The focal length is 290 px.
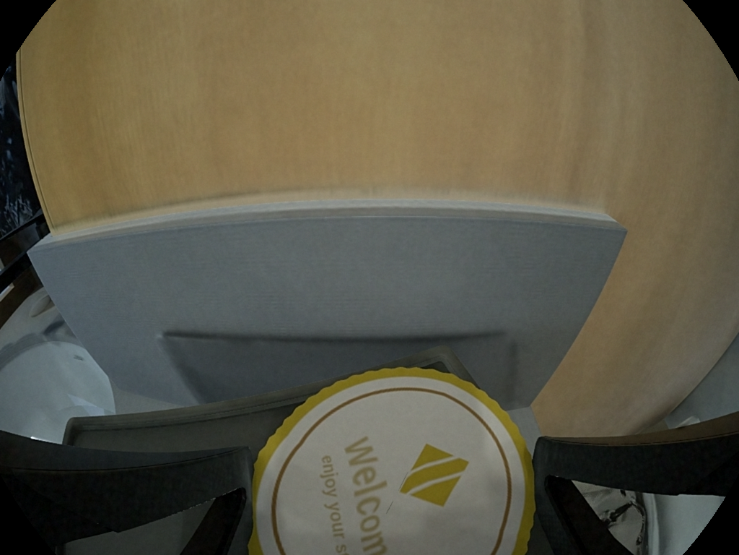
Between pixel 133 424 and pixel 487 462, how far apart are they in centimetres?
13.6

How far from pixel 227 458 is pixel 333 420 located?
0.034 metres

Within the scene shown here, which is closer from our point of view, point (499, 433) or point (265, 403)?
point (499, 433)

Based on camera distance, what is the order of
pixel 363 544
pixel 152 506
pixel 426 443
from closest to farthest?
pixel 152 506
pixel 363 544
pixel 426 443

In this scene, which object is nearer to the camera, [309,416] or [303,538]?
[303,538]

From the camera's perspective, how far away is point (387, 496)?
0.186 feet

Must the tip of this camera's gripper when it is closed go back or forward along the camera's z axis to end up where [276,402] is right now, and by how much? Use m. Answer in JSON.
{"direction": "forward", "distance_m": 0.044}

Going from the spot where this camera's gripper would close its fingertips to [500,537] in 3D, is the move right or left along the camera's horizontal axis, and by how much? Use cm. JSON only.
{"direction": "right", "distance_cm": 2.5}

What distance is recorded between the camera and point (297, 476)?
2.38 inches

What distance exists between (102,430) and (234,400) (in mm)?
77

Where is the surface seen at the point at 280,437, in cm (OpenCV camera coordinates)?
(-2.5, 4.5, 7.0)

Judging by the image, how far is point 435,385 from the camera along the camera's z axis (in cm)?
8.3

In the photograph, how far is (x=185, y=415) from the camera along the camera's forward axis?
9.2 cm

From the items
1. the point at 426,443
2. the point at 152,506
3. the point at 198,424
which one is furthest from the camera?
the point at 198,424

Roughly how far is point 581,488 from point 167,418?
2.040 feet

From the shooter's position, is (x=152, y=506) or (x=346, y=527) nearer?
(x=152, y=506)

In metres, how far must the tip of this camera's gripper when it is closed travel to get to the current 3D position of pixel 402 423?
0.018

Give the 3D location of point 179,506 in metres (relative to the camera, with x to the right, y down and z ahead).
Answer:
(-0.030, 0.037, 0.028)

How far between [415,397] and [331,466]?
0.032 meters

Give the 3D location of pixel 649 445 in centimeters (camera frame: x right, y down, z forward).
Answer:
(4.5, 2.7, 2.5)

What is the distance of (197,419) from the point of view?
0.307 feet

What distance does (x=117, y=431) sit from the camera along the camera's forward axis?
0.082m

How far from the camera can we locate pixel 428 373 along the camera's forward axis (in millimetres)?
87

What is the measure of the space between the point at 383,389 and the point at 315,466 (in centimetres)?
3.1

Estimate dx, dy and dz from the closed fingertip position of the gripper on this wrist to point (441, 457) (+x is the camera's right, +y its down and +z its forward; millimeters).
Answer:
(12, -2, 6)

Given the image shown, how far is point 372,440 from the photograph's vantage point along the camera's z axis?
0.229 ft

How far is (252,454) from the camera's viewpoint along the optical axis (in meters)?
0.087
